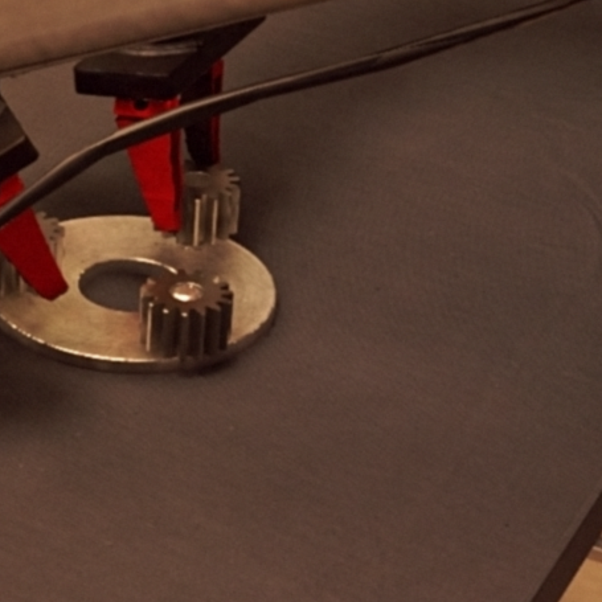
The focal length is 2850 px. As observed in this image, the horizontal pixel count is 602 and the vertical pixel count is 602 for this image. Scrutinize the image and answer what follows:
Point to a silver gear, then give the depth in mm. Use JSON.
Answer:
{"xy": [177, 320], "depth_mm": 1293}

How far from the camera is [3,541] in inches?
46.43

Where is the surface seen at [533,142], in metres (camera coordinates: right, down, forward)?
(0.126, -0.086, 1.537)

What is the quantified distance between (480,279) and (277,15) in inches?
12.42

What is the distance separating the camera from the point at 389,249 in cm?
142.1

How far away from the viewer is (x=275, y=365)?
1.32m

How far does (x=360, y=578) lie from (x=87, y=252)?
10.94 inches

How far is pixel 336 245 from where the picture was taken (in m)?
1.42

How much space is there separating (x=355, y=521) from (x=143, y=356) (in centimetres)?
14.7

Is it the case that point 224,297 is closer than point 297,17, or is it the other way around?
point 224,297

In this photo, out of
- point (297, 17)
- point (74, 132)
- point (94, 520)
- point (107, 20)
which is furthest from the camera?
point (297, 17)

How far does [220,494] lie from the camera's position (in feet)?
4.01

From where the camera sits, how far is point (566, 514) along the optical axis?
1.23m

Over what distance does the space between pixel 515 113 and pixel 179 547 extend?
0.47 meters

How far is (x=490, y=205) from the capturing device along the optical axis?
146.9 cm

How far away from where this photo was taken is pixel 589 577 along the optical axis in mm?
2746

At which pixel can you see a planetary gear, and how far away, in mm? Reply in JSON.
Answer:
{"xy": [211, 188], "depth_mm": 1371}

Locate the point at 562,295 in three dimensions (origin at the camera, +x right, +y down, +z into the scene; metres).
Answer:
(0.128, -0.003, 1.393)

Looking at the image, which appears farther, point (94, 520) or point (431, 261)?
point (431, 261)
